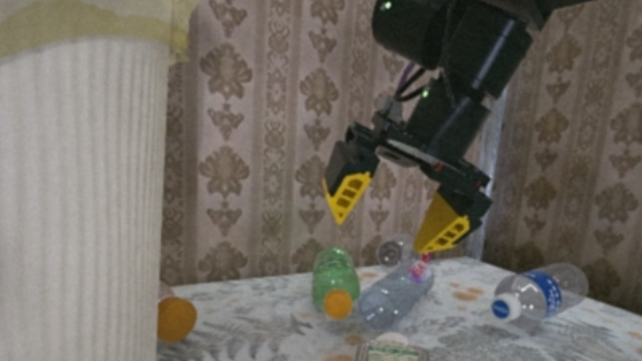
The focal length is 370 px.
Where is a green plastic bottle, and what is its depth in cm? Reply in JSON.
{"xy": [335, 271], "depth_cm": 43.5}
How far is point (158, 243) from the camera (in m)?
0.258
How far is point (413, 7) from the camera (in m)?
0.293
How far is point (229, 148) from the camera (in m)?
0.523
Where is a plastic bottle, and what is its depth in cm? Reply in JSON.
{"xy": [413, 279], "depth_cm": 45.9}
